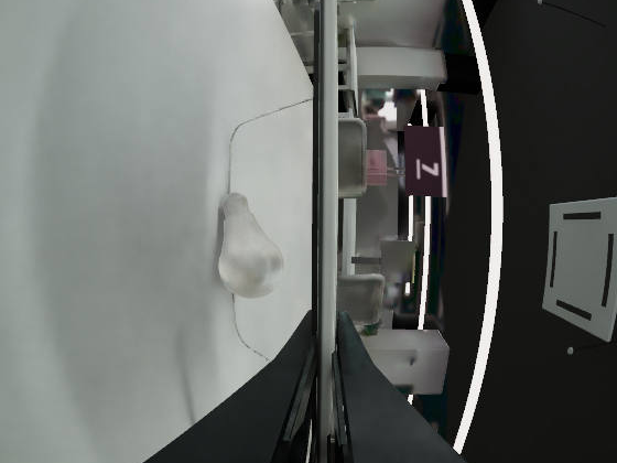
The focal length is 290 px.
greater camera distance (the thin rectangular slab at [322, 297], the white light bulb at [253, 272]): The white light bulb
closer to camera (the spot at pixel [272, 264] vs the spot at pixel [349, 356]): The spot at pixel [349, 356]
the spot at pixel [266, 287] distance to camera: 26.2 cm
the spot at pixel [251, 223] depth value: 27.5 cm
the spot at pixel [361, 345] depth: 7.1 cm
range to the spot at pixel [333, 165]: 6.3 cm
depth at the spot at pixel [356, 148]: 148.3 cm
